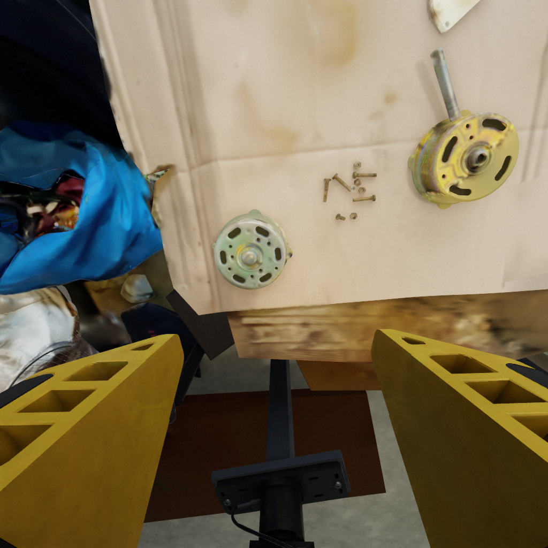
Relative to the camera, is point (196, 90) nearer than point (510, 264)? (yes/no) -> Yes.
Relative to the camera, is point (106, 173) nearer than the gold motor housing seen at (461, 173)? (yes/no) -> No.
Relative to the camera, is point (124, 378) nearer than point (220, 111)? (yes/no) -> Yes.
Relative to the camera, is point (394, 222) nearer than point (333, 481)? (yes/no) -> Yes.
